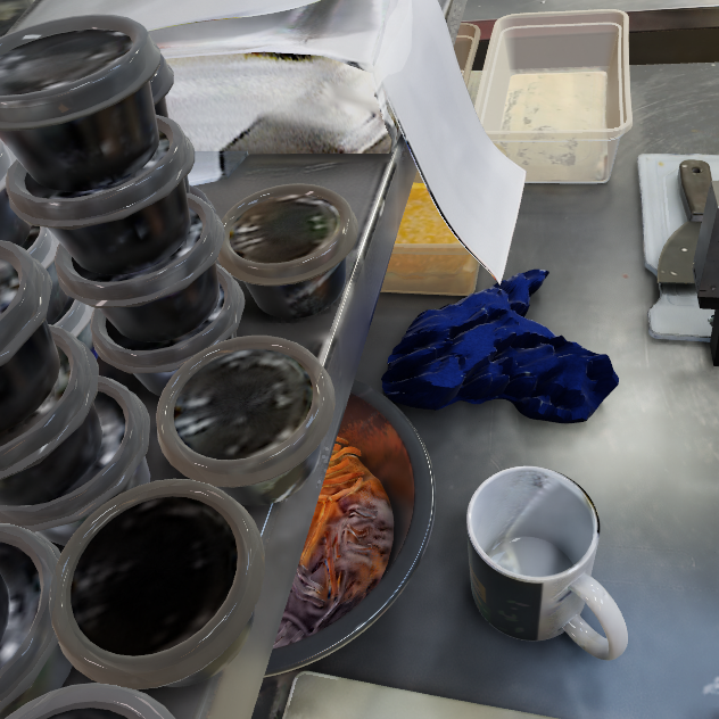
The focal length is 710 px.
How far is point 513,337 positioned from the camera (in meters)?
0.647

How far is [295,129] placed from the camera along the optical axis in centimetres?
29.7

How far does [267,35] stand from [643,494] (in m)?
0.448

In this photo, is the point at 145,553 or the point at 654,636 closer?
the point at 145,553

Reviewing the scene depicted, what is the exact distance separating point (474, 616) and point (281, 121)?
37.8cm

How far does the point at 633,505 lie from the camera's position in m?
0.557

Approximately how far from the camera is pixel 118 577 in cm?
15.0

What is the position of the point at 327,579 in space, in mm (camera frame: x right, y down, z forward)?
(-24, 162, 525)

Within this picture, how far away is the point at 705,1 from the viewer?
124.3 cm

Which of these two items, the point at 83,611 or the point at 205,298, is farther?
the point at 205,298

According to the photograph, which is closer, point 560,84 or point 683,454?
point 683,454

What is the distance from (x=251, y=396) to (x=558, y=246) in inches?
25.94

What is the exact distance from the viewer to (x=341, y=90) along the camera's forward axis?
28.0 cm

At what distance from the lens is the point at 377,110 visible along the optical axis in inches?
11.15

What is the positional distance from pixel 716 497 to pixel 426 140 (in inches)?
15.64

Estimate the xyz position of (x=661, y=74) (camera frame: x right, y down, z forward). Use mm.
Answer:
(419, -396, 992)

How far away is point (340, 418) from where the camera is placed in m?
0.252
